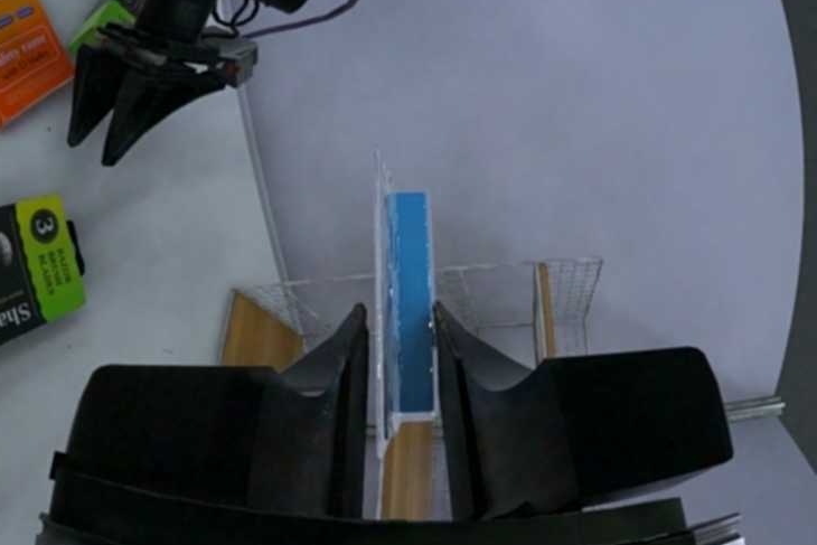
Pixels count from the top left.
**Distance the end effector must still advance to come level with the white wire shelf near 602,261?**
19.8 cm

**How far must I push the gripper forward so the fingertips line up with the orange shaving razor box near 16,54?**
22.4 cm

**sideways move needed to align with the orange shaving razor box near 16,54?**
33.4 cm to the left

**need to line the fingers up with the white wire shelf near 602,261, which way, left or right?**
Right

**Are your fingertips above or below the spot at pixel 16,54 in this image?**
Below

